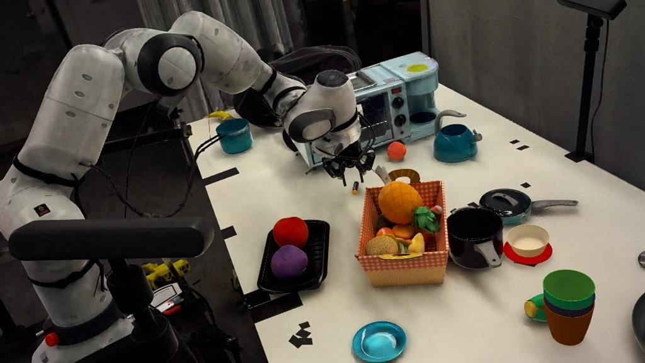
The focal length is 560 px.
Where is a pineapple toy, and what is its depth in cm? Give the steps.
Pixel: (395, 203)
Endpoints: (381, 189), (438, 231)
Span in pixels = √((438 - 381)² + (231 - 189)²) = 71 px
Actual span ≈ 15.2 cm
Depth = focal length × actual span / span in pixels = 560 × 15.2 / 71 = 119.9 cm
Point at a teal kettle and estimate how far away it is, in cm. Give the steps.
Pixel: (445, 148)
Endpoints: (456, 162), (459, 112)
Span in pixels = √((459 - 456)² + (162 - 112)²) = 50 px
Actual span ≈ 13.4 cm
Depth = focal length × actual span / span in pixels = 560 × 13.4 / 50 = 150.1 cm
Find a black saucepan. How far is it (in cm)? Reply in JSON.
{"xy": [484, 246], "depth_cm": 108.7}
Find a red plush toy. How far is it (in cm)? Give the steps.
Pixel: (299, 235)
Endpoints: (272, 232), (308, 232)
Span in pixels = 308 - 272 = 36 px
Actual span ≈ 8.1 cm
Depth = focal length × actual span / span in pixels = 560 × 8.1 / 36 = 126.0 cm
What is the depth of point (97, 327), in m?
0.985
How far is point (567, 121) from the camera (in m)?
2.020
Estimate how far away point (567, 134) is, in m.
2.048
